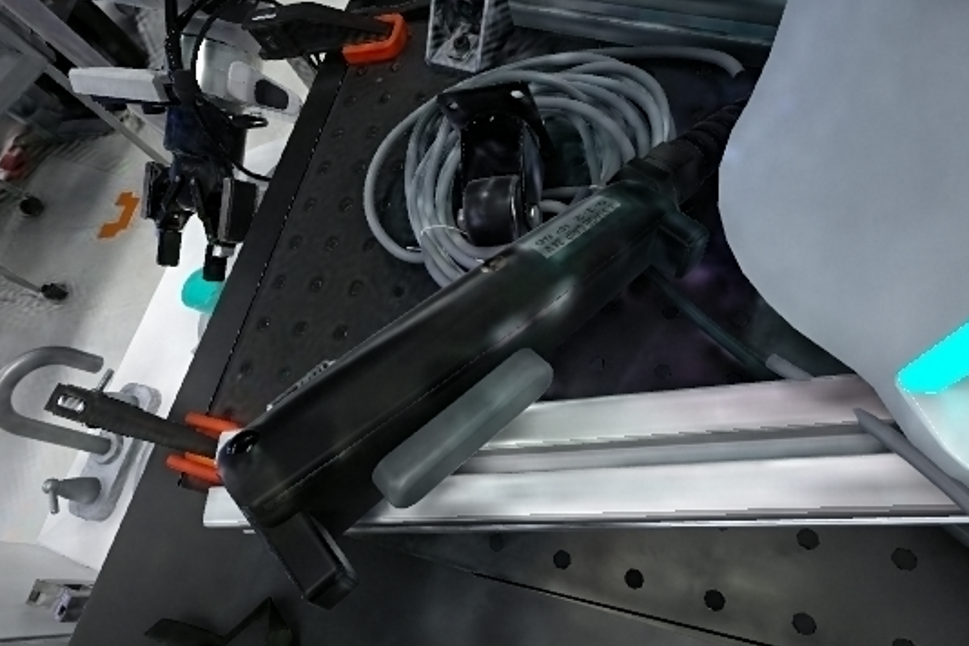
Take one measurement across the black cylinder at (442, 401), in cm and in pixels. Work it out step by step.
Real span ≈ 16.9 cm
Edge pixels: (259, 539), (689, 217)
Span in the image = √((689 − 259)² + (539 − 217)²) = 537 px
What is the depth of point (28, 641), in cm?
38.2
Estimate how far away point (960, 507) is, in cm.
13.6
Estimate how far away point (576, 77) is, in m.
0.27
